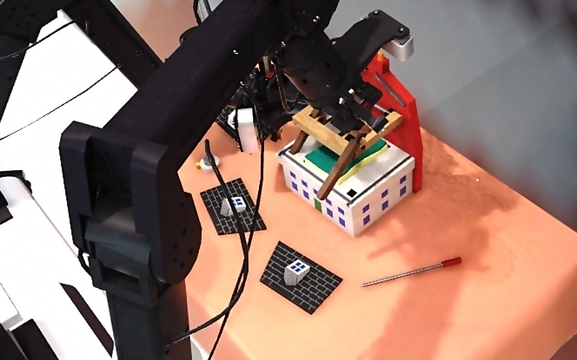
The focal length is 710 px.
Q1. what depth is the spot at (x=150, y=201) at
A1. 49.1 centimetres

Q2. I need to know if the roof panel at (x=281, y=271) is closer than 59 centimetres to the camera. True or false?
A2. false

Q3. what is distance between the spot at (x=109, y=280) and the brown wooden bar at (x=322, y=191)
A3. 37.6 centimetres

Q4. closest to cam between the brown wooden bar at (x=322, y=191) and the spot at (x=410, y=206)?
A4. the brown wooden bar at (x=322, y=191)

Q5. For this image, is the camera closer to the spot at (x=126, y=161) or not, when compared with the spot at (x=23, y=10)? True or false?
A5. true

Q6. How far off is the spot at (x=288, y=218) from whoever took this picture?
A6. 107.5 centimetres

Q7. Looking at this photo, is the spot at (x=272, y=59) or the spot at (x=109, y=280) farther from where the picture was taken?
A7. the spot at (x=272, y=59)

